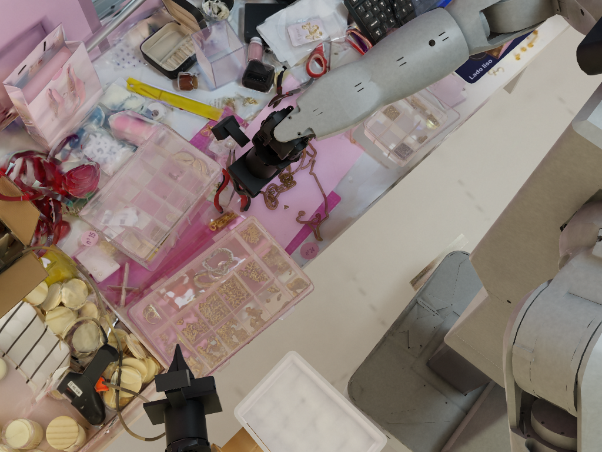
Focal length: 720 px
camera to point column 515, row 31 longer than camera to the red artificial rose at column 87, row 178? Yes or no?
no
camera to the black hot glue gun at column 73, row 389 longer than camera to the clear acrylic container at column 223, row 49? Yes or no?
no
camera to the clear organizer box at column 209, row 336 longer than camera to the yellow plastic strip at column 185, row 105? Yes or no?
no
